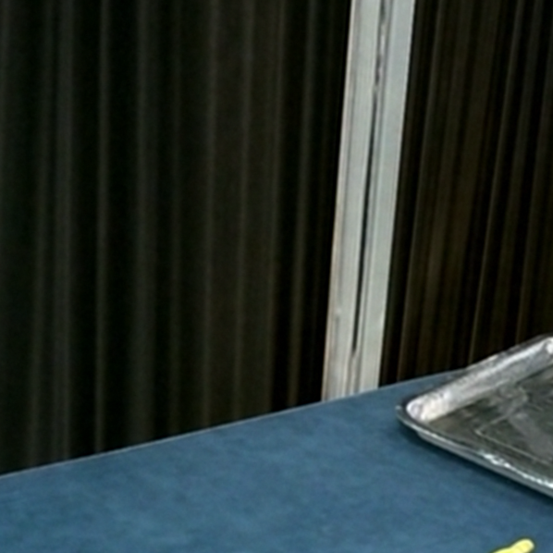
Q1. The surface at [549, 532] is how far from the surface at [425, 103]?
(A) 42.3cm
(B) 20.1cm
A1. A

Q2. I'd like the distance from the camera to the surface at [49, 474].
(A) 67.5cm
(B) 106.1cm
A2. B

Q3. quick q: the surface at [228, 151] under 80cm from the cam?
(A) Yes
(B) No
A3. B

Q4. how far away is the surface at [549, 532] from the camera in this shot
(A) 221.8cm
(B) 478.5cm
(C) 102.8cm
A4. C

Q5. From where the camera sits, does the surface at [387, 85] lie nearer than the surface at [535, 150]?
(A) No
(B) Yes
A5. B

Q6. The surface at [79, 408] is how far from the camera?
(A) 118.0cm
(B) 73.4cm
A6. A

Q7. the camera and the surface at [425, 103] less than 53cm apart?
(A) Yes
(B) No
A7. B

